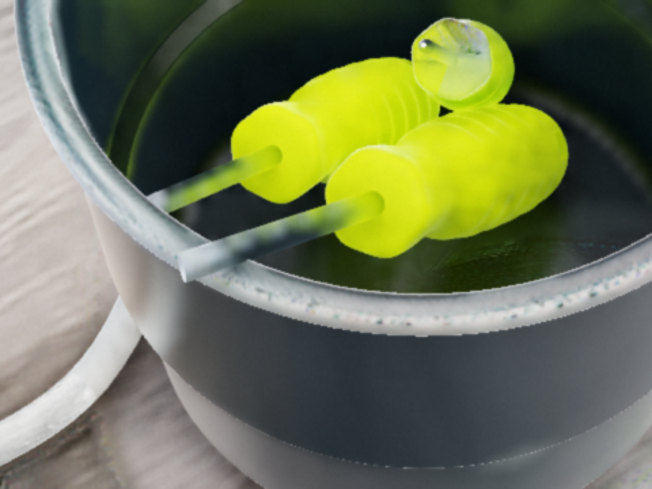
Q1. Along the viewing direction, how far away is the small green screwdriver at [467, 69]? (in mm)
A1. 667

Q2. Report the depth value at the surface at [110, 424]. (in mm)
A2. 715

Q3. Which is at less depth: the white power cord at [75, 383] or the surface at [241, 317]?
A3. surface at [241, 317]

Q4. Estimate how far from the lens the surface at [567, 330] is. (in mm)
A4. 602

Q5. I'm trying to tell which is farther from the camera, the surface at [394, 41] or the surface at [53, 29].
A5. surface at [394, 41]

